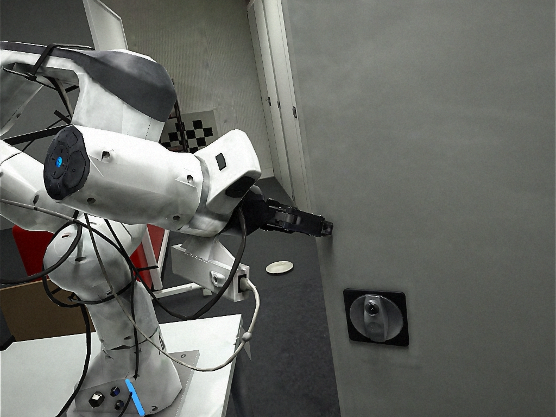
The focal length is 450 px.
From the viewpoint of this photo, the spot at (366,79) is 53.0 centimeters away.
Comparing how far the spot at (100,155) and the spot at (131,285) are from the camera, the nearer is the spot at (100,155).
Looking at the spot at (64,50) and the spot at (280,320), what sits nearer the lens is the spot at (64,50).
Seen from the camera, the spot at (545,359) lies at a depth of 56.2 centimeters.
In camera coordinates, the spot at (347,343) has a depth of 67.5 centimeters.
